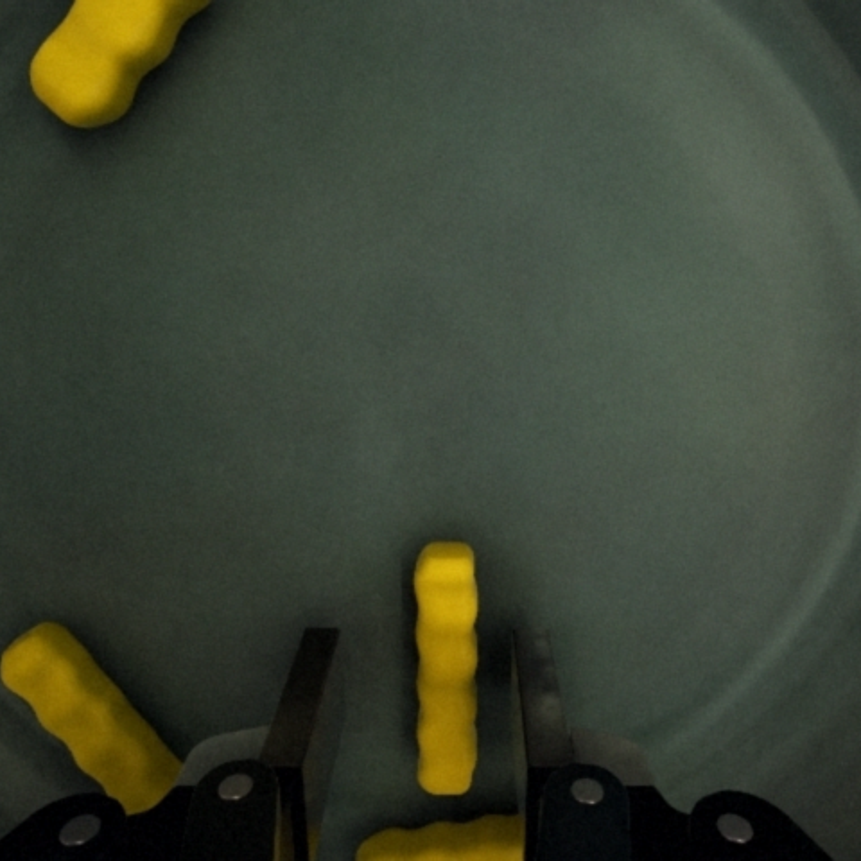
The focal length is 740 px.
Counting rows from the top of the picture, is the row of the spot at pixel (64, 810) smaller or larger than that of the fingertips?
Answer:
larger
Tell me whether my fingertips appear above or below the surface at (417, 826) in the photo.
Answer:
above
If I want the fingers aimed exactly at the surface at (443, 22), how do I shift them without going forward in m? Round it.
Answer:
right by 0.00; up by 0.12
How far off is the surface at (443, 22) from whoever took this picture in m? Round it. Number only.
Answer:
0.12
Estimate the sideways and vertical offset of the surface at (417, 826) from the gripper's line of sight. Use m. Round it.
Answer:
left by 0.00; down by 0.04
